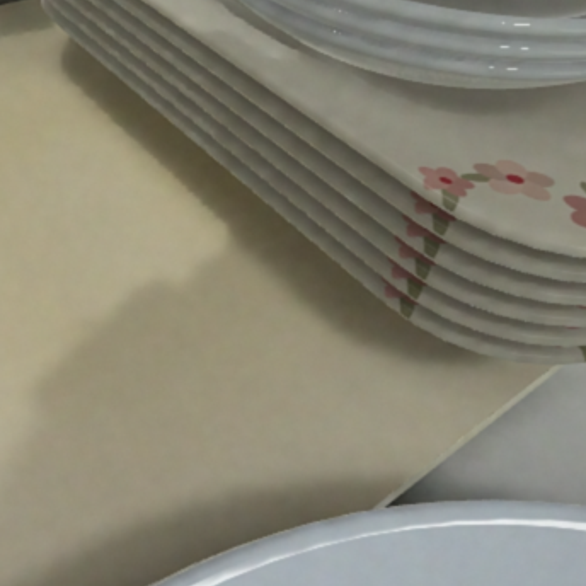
[request] So how far away from us is the white plate at (x=452, y=70) in this picture? I need it in millimeters. Answer in JSON.
[reply] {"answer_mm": 171}
[request] If you measured from the camera, would pixel (x=213, y=82) or pixel (x=132, y=442) be closer? Answer in JSON.
[reply] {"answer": "pixel (x=132, y=442)"}
[request] Does pixel (x=224, y=133) lie beyond 400 millimetres of the camera? Answer in JSON.
[reply] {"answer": false}
[request] Which is closer to where the photo was taken from, pixel (x=91, y=87) or pixel (x=201, y=380)? Answer in JSON.
[reply] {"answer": "pixel (x=201, y=380)"}
[request] Depth of pixel (x=368, y=522) from the viewer? I need it in millimeters. Answer in JSON.
[reply] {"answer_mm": 121}
[request] is pixel (x=452, y=201) further away than 300 millimetres from cam
Answer in JSON.
[reply] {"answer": false}
